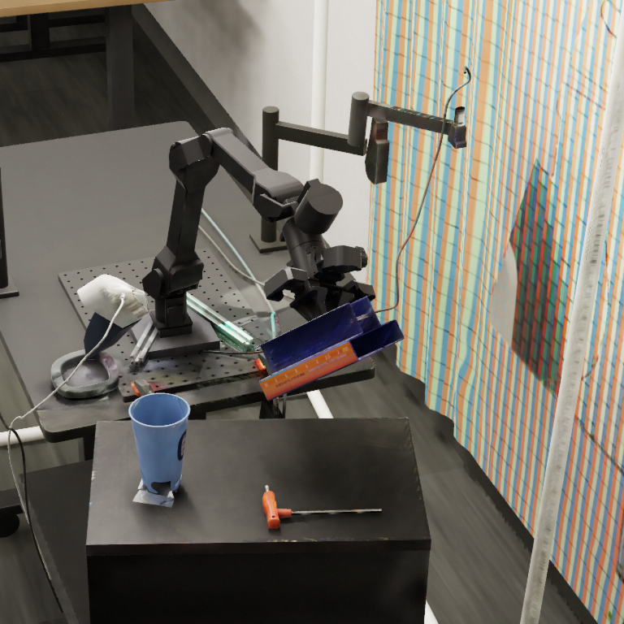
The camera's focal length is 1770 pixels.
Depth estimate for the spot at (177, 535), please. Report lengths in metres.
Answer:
About 2.56 meters.
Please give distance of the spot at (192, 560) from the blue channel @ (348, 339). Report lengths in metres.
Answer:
That's roughly 0.39 meters.
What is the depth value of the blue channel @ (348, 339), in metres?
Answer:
Approximately 2.56 meters.
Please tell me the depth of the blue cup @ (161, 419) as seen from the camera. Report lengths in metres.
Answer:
That's 2.65 meters.
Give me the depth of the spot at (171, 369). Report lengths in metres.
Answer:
Depth: 3.09 meters.
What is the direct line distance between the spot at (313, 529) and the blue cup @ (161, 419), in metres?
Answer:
Straight line: 0.28 meters.
